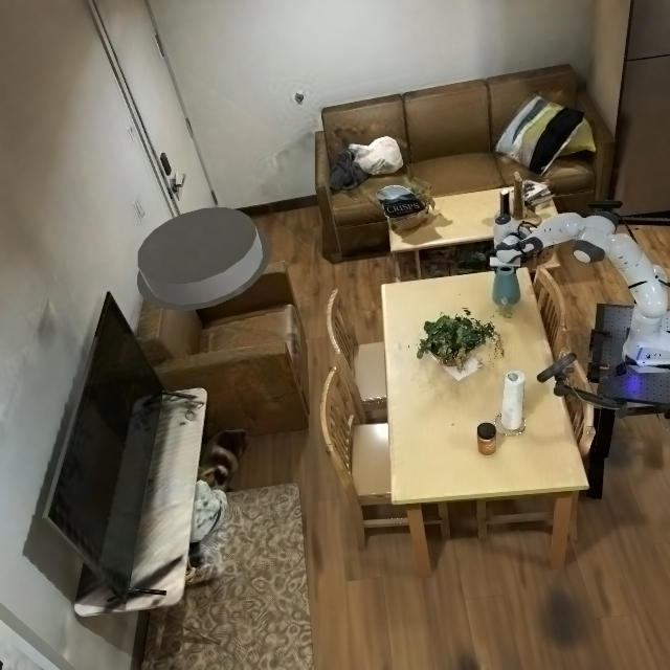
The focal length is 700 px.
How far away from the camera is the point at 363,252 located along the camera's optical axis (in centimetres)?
510.9

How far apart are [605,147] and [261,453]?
287.1cm

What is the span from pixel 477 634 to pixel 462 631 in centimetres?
6.8

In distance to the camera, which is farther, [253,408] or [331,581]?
[253,408]

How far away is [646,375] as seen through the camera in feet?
9.653

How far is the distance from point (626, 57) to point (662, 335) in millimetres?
1996

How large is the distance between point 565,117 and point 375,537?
9.839ft

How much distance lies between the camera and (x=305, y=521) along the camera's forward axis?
3624 mm

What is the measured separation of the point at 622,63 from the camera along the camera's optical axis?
13.537 feet

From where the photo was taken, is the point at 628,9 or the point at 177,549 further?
the point at 628,9

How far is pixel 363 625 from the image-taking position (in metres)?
3.195

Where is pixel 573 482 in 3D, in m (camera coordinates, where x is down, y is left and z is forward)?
(0.566, -0.916, 2.705)

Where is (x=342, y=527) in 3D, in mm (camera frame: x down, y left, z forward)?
(974, -40, 3566)

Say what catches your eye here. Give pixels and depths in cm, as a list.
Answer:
- dining chair (373,473): 323.6 cm
- light blue watering can (506,281): 326.7 cm
- green plant (453,339): 311.5 cm

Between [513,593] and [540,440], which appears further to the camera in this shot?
[513,593]

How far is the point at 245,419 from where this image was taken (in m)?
3.932

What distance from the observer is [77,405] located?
8.237 feet

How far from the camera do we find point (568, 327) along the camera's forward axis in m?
4.261
